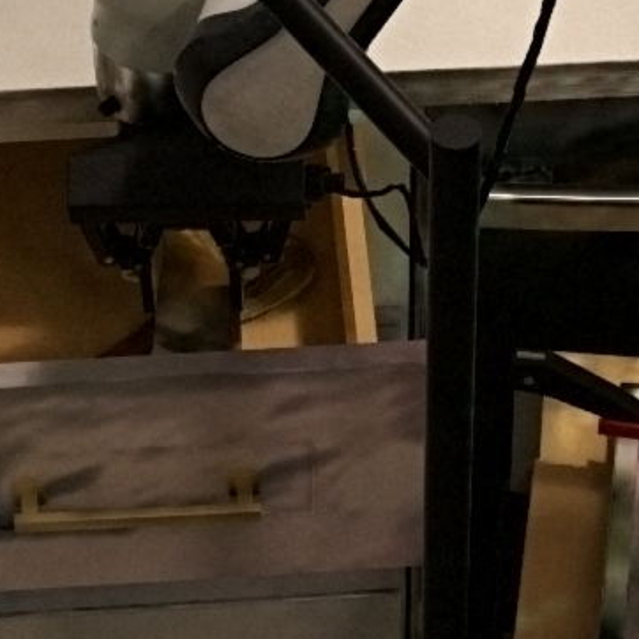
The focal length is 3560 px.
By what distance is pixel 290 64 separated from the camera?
75.57 inches

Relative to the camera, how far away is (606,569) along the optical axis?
212.2 cm

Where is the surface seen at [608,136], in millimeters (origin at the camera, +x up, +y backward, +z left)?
(118, -2287, -186)

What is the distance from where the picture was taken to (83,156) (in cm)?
206.3

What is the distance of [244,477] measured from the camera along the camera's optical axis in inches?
85.03

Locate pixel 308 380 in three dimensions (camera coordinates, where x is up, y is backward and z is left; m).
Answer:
(-0.036, -2.104, 0.007)

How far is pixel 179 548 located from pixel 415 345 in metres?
0.212

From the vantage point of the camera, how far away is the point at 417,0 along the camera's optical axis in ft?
7.391

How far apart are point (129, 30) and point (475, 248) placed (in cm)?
43.0

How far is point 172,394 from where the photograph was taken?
2.105 meters

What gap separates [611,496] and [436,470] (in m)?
0.407

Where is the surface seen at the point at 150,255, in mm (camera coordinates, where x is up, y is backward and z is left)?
(40, -2196, 104)

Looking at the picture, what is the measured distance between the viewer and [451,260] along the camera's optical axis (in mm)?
1671

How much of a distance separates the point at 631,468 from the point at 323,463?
0.623 ft

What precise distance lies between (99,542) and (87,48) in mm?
309

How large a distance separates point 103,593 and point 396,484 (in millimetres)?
445

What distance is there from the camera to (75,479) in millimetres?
2157

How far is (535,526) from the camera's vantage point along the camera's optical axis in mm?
2197
